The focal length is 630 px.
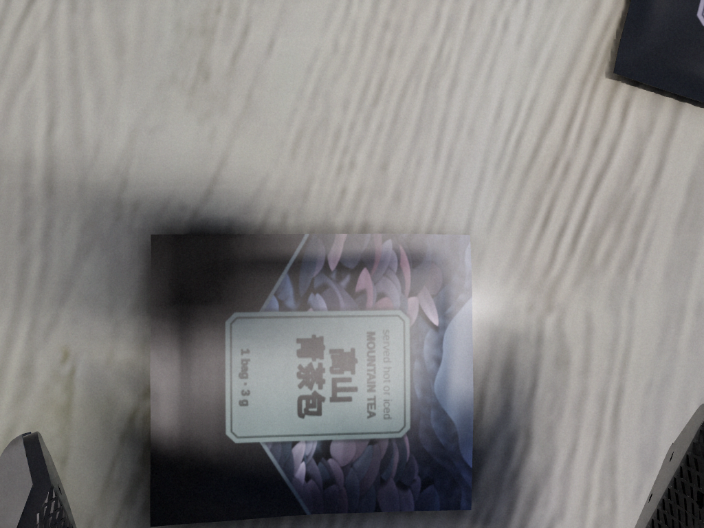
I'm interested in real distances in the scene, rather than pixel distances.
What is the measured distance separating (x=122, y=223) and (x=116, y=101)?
0.035m

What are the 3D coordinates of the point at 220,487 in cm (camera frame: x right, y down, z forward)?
(-3.6, 6.1, 17.3)

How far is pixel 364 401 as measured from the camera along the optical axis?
17.6 cm

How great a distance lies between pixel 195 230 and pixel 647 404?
0.142 m

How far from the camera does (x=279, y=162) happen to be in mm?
180

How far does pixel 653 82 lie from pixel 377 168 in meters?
0.084

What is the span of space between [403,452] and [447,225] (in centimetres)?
6.6

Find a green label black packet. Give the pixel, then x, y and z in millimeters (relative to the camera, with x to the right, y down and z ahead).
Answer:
(342, 359), at (-3, 27, 175)

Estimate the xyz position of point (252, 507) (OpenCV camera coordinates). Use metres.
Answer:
(-0.028, 0.067, 0.175)

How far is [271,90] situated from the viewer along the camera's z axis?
180mm

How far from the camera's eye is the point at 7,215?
0.577ft

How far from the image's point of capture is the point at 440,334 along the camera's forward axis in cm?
17.9

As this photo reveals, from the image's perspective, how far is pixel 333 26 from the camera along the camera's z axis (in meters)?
0.182

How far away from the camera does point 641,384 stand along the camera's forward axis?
186 millimetres

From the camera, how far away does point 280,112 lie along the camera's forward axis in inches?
7.11
